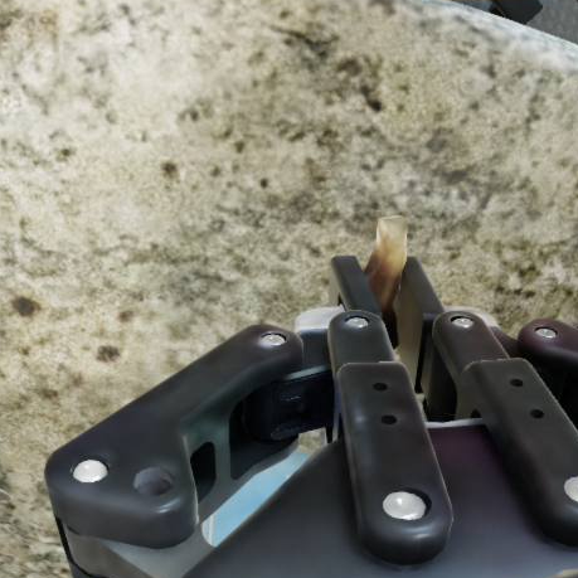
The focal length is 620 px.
Q: how far away is pixel 448,249 from the camera in this shot
A: Approximately 9.8 in
Q: What distance separates pixel 256,110 from the camera?
A: Approximately 8.7 in
Q: I'd like the distance from the camera to pixel 24,305.
A: Approximately 9.8 in
Q: Work out how far pixel 166,51 is from the camera's viewpoint.
A: Approximately 8.2 in
Q: From pixel 256,110, how far is pixel 312,460?
A: Approximately 6.1 in
